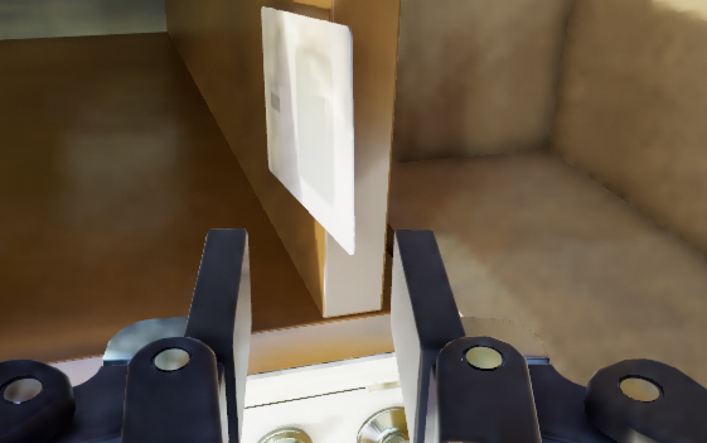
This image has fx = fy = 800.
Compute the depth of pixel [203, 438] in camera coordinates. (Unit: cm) 9.1cm
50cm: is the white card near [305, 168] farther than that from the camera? No
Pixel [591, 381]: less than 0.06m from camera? No
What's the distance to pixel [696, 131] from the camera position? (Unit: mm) 252mm
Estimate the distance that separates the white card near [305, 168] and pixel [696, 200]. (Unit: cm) 12.3cm
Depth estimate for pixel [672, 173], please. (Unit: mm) 264mm
